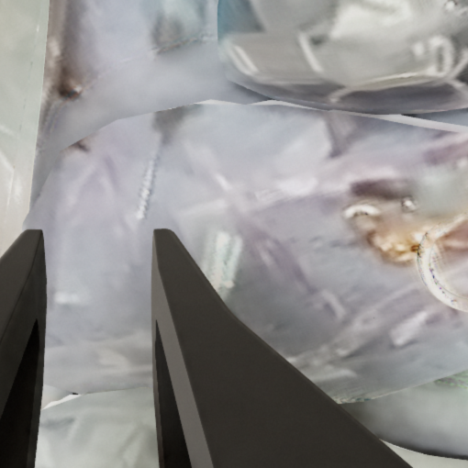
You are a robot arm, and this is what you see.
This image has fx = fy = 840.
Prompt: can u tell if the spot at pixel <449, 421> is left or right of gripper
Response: Right.

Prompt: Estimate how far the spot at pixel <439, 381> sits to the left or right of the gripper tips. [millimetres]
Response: Right 94 millimeters.

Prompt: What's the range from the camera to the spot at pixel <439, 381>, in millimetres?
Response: 239 millimeters.

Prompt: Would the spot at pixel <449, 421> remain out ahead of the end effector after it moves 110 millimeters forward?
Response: No.

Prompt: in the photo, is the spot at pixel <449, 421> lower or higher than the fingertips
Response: Lower.

